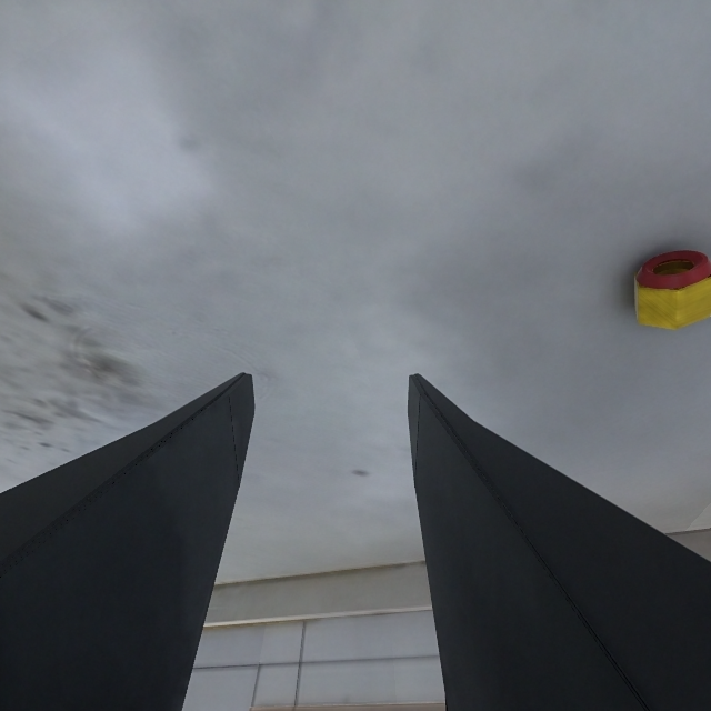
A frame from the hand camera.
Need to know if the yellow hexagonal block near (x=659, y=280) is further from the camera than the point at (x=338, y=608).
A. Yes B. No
B
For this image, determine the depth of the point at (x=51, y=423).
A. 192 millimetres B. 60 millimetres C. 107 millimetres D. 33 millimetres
A
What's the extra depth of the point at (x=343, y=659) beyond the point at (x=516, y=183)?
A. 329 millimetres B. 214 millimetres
B
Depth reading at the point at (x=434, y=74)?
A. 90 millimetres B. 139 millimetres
A
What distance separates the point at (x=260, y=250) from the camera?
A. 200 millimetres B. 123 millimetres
B
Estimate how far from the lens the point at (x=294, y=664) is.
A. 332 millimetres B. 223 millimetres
A
